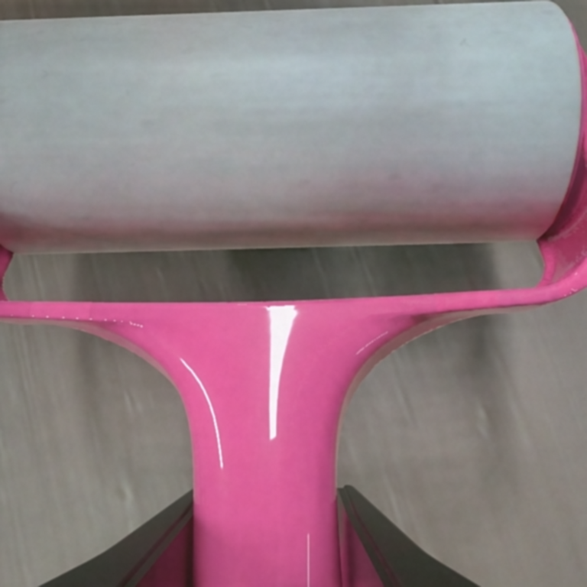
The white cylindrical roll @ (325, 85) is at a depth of 9 cm.
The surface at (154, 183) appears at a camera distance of 10 cm.
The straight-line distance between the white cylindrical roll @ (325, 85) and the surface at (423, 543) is 11 cm.
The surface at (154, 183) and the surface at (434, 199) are 5 cm apart.
